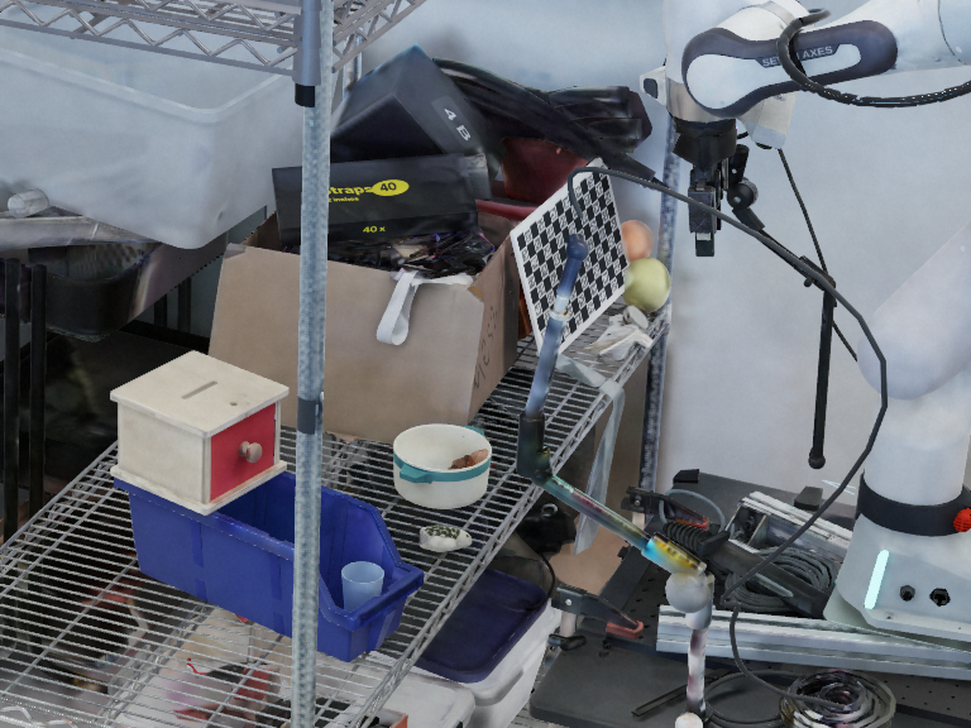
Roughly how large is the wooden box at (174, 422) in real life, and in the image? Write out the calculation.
Physical span ≈ 22.9 cm
Opposite edges: (110, 398), (286, 466)
Span in pixels = √((286 − 110)² + (466 − 398)²) = 189 px
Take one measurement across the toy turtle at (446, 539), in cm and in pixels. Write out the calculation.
Physical span ≈ 6.4 cm
Opposite edges: (419, 539), (471, 539)
Span in pixels = 471 − 419 = 52 px
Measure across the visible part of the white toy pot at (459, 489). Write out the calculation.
Physical span ≈ 12.1 cm
Opposite edges: (393, 467), (489, 467)
Span in pixels = 489 − 393 = 96 px
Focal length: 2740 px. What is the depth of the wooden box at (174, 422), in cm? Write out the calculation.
Distance from the camera = focal length × physical span ÷ span in pixels = 2740 × 22.9 ÷ 189 = 332.0 cm
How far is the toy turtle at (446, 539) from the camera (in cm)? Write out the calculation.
Distance from the camera = focal length × physical span ÷ span in pixels = 2740 × 6.4 ÷ 52 = 337.2 cm
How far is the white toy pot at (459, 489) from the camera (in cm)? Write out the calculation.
Distance from the camera = focal length × physical span ÷ span in pixels = 2740 × 12.1 ÷ 96 = 345.4 cm
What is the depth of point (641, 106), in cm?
386.2
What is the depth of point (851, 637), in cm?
307.5
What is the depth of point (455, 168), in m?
3.750
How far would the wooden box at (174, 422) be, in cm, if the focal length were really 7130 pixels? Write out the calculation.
Distance from the camera = focal length × physical span ÷ span in pixels = 7130 × 22.9 ÷ 189 = 863.9 cm
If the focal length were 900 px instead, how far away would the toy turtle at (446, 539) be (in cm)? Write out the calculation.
Distance from the camera = focal length × physical span ÷ span in pixels = 900 × 6.4 ÷ 52 = 110.8 cm
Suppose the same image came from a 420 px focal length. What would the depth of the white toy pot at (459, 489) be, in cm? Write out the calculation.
Distance from the camera = focal length × physical span ÷ span in pixels = 420 × 12.1 ÷ 96 = 52.9 cm
